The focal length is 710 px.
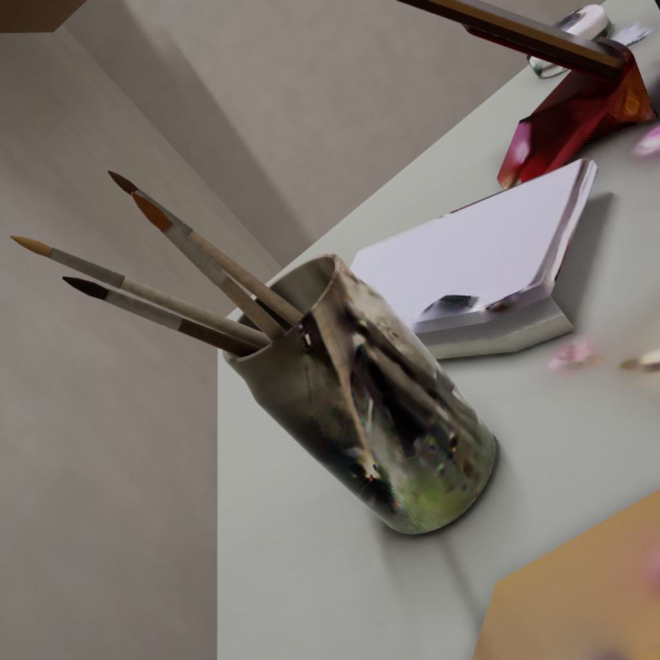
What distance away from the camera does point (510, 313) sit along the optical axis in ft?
1.208

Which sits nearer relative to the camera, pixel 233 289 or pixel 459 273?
pixel 233 289

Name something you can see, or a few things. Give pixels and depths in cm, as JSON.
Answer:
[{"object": "brush", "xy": [125, 301], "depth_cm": 24.9}, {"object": "paintbrush cup", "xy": [377, 372], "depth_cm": 27.3}, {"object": "phone", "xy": [606, 66], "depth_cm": 42.6}]

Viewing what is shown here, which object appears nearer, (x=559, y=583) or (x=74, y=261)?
(x=559, y=583)

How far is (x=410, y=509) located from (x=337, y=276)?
0.104 metres

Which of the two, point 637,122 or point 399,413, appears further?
point 637,122

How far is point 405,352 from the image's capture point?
0.283m

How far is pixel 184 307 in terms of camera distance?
11.41 inches

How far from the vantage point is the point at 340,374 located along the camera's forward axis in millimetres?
267

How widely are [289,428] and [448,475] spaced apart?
6.8 centimetres

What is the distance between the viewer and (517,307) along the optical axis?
343mm

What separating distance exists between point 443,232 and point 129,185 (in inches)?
8.52

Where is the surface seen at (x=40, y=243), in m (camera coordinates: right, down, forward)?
(-0.112, -0.034, 0.276)

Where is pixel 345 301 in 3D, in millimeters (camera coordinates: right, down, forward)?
(6, -11, 271)

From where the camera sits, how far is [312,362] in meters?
0.265

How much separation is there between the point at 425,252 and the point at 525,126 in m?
0.139

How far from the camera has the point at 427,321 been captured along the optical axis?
0.377 m

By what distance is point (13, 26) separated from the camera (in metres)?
1.337
